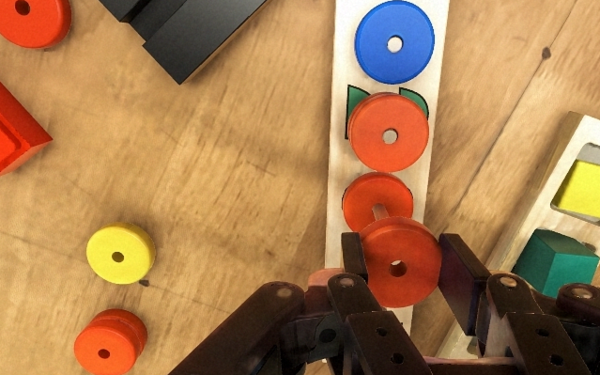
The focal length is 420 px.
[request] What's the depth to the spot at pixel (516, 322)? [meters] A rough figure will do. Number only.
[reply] 0.10
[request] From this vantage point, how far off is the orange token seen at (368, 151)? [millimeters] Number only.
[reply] 199
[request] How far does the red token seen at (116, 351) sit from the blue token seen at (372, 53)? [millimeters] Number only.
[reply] 222
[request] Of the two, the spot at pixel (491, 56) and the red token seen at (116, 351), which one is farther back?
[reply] red token seen at (116, 351)
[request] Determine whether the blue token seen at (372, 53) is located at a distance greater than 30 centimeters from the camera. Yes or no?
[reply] No.
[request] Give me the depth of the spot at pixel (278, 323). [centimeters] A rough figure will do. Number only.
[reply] 11
